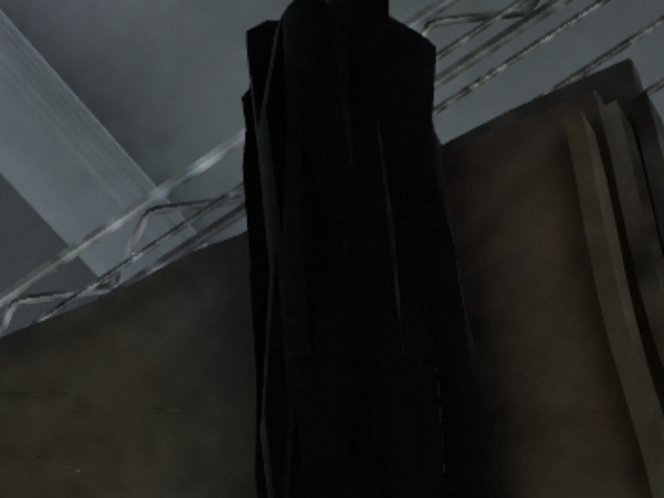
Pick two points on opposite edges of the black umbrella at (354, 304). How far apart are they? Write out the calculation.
True size ≈ 5.9 cm
Endpoints: (252, 312), (461, 296)
Size in pixels = √((461 − 252)² + (312 − 296)²) = 210 px
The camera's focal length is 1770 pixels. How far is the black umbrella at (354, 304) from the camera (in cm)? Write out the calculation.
Depth = focal length × true size ÷ size in pixels = 1770 × 5.9 ÷ 210 = 49.7 cm
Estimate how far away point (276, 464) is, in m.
0.445
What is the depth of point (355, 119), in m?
0.536
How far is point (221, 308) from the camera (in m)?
0.584
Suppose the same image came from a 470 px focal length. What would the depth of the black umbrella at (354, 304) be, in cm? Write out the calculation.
Depth = focal length × true size ÷ size in pixels = 470 × 5.9 ÷ 210 = 13.2 cm
